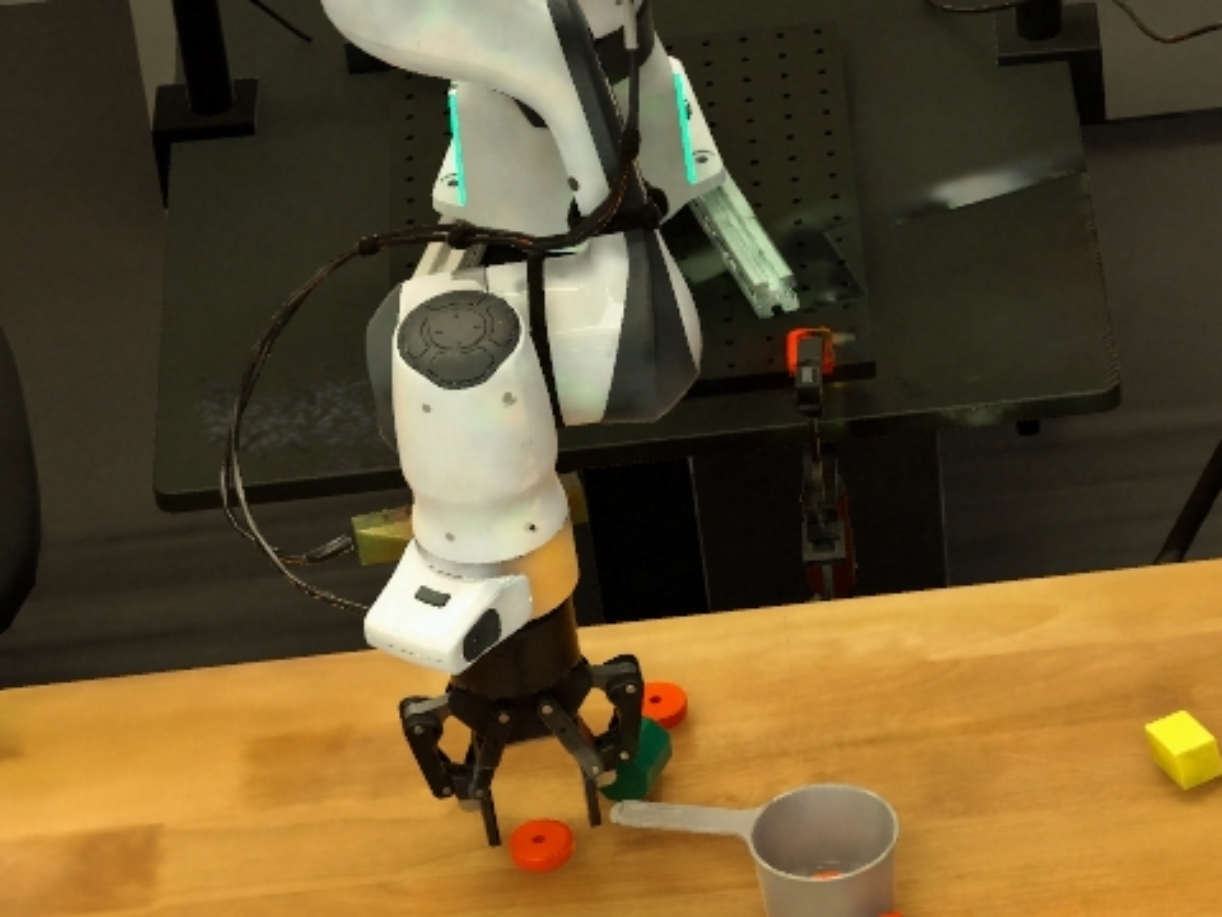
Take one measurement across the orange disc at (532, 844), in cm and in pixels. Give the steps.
Real size ≈ 3.8 cm
Edge pixels: (509, 844), (574, 844)
Apparent size = 574 - 509 = 65 px
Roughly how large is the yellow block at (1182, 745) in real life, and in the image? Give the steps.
Real size ≈ 4.3 cm
Edge pixels: (1171, 716), (1198, 784)
Apparent size = sqrt((1198 - 1171)^2 + (784 - 716)^2) = 73 px
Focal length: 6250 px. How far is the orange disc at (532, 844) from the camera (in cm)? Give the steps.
Depth = focal length * real size / apparent size = 6250 * 3.8 / 65 = 365.4 cm
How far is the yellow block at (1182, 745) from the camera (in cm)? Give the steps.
Depth = focal length * real size / apparent size = 6250 * 4.3 / 73 = 368.2 cm
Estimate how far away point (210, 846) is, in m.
3.67
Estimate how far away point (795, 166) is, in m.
4.08
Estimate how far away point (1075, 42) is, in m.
4.18
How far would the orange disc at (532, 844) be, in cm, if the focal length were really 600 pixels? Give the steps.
Depth = focal length * real size / apparent size = 600 * 3.8 / 65 = 35.1 cm
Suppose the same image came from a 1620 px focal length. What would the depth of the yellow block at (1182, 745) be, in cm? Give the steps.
Depth = focal length * real size / apparent size = 1620 * 4.3 / 73 = 95.4 cm
